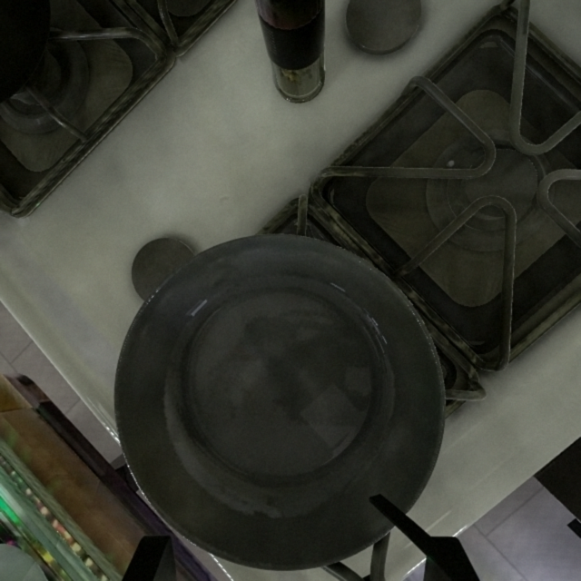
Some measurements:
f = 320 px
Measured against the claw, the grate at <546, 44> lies right.
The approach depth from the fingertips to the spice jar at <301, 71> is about twenty centimetres.
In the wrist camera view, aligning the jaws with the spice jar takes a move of one centimetre to the right and nineteen centimetres up.
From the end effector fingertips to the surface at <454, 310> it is twenty-four centimetres.
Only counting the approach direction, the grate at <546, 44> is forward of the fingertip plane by twenty-two centimetres.
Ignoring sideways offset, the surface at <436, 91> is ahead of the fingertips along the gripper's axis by nineteen centimetres.
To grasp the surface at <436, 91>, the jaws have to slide right.
